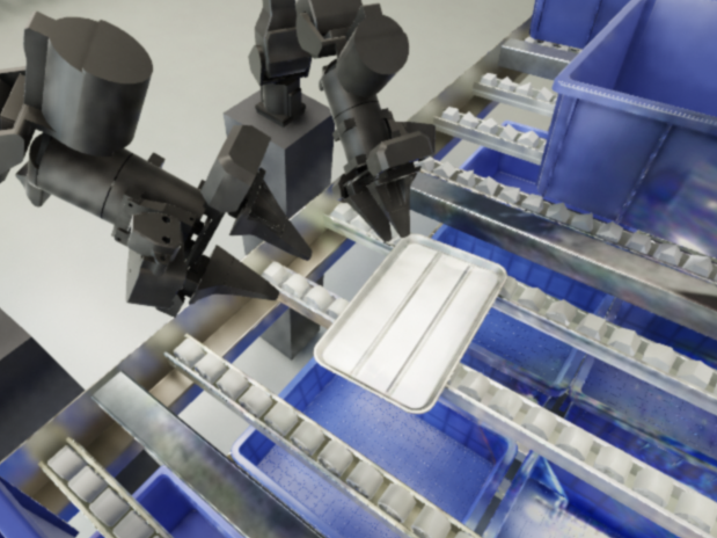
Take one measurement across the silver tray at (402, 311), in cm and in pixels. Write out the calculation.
True size: about 15.2 cm
Opposite edges: (362, 287), (467, 348)
Apparent size = sqrt((467 - 362)^2 + (348 - 287)^2) = 121 px
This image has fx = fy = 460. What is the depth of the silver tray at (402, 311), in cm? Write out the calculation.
Distance from the camera = focal length * true size / apparent size = 460 * 15.2 / 121 = 57.8 cm
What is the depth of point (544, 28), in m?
0.976
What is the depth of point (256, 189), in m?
0.349
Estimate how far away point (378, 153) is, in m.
0.470
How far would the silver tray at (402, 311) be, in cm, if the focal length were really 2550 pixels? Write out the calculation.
Distance from the camera = focal length * true size / apparent size = 2550 * 15.2 / 121 = 320.3 cm
